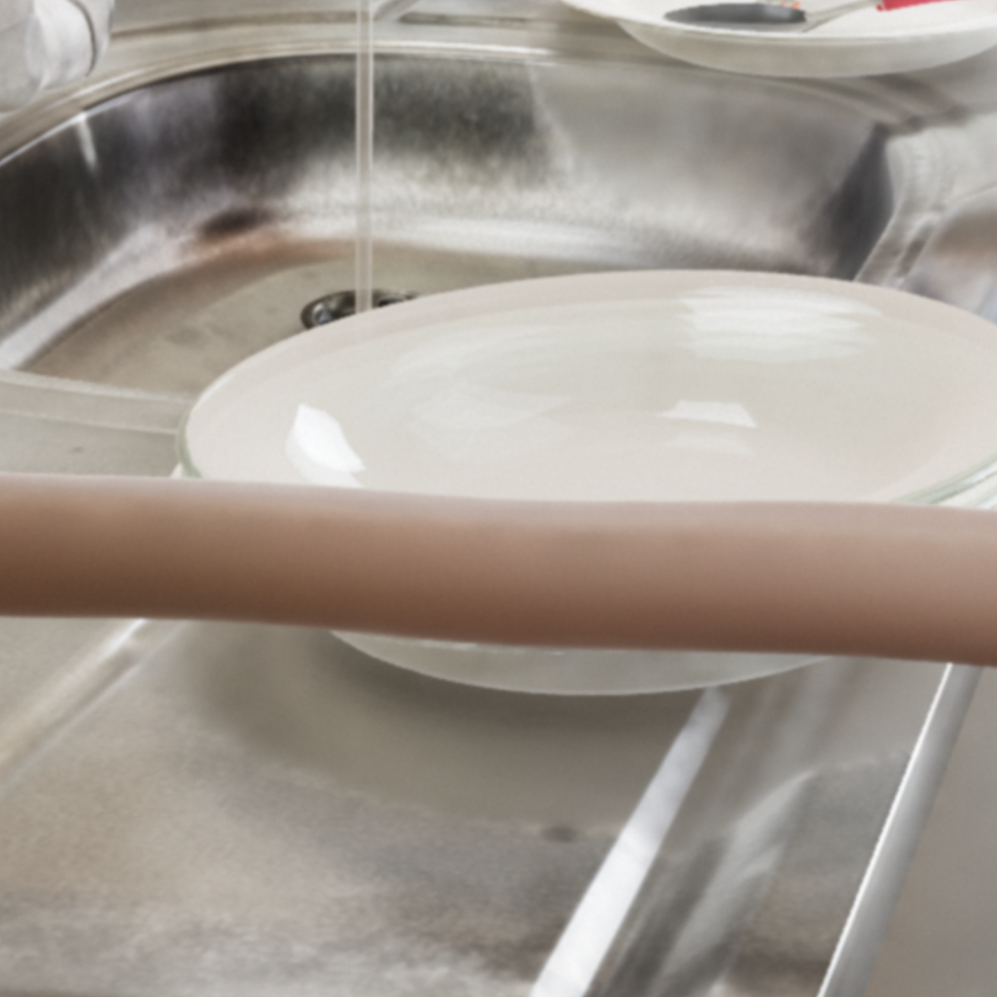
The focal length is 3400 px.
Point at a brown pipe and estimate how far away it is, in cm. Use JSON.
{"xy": [159, 538], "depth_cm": 58.2}
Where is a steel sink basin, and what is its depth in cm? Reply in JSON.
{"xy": [201, 183], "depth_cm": 139.8}
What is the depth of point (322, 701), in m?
0.804
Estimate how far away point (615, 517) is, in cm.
56.5
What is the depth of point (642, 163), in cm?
141.4
